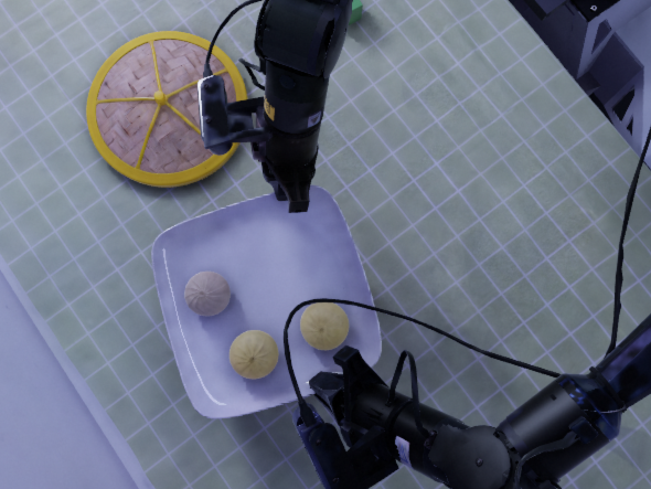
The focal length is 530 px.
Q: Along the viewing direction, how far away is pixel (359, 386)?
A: 0.524 meters or so.
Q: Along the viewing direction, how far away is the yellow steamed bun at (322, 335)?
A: 0.582 meters or so.
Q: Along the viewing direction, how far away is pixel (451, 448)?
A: 0.430 meters or so.
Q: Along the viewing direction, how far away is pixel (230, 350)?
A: 0.591 meters or so.
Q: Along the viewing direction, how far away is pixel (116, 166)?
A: 0.708 meters or so.
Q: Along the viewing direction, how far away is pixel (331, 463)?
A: 0.460 meters or so.
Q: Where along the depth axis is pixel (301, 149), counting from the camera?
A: 0.518 meters from the camera.
